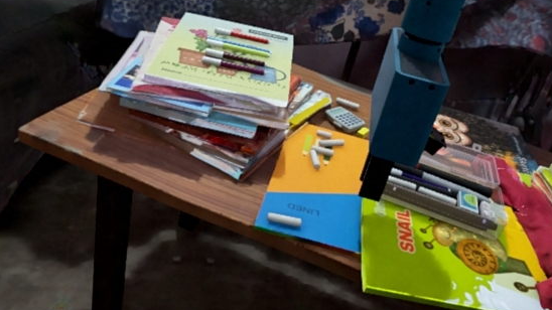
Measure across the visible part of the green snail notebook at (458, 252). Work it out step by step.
Actual span: about 20.9 cm
Edge pixels: (361, 234), (541, 269)
Span in the image = sqrt((541 - 361)^2 + (269 - 234)^2) = 183 px
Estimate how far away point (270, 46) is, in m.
0.725
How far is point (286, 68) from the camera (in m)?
0.665
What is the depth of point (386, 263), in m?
0.477
